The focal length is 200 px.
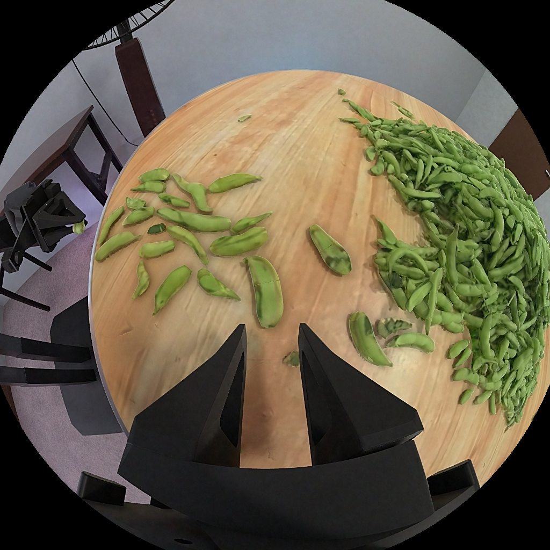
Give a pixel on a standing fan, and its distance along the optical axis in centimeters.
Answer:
[144,86], 35.2 centimeters

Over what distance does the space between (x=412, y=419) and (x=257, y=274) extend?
5.35 inches

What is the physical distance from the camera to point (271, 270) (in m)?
0.157

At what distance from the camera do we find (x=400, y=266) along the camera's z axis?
0.159 metres

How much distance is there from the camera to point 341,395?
0.048m

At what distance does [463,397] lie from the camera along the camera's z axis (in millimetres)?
121

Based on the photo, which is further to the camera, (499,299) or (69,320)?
(69,320)

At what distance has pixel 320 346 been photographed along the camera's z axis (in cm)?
7.7

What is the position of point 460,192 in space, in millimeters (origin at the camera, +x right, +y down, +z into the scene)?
(227, -102, 162)

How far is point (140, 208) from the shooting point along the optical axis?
6.90 inches

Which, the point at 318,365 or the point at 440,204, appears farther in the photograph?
the point at 440,204

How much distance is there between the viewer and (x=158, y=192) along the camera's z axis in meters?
0.189

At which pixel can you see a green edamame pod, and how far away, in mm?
(269,292), 151 mm

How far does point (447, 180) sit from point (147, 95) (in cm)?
81.7

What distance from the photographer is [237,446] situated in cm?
6.8

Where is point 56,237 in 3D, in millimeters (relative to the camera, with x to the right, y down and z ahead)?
(-310, -53, 166)

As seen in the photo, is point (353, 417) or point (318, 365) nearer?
point (353, 417)

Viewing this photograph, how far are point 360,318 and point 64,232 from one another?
372mm

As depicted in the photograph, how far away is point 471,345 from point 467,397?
60mm
